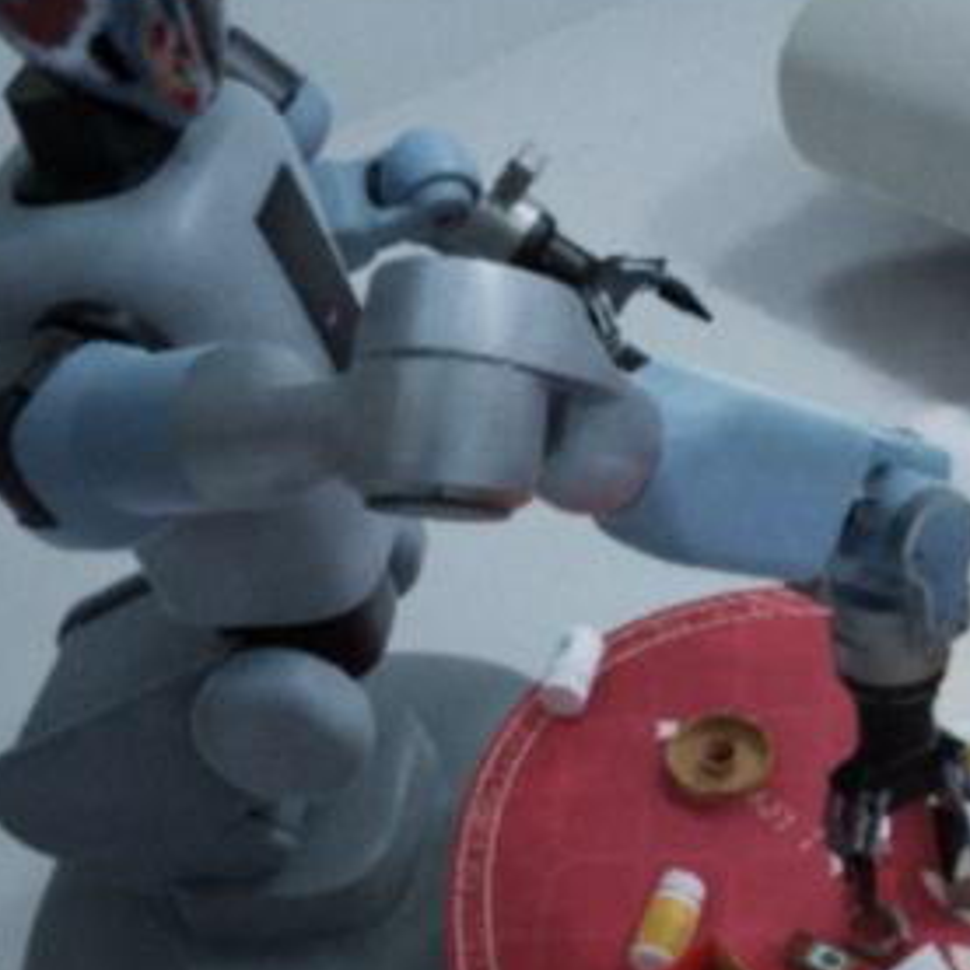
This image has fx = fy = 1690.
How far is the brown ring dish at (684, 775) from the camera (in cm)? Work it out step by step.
True size ≈ 8.3 cm
Edge pixels: (669, 770), (769, 745)
Size in pixels = √((769 - 669)² + (770 - 745)²) = 103 px
Distance = focal length × true size / size in pixels = 1690 × 8.3 / 103 = 136.2 cm
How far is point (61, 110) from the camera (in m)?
1.067
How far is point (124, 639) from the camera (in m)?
1.486
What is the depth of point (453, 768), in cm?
162.8
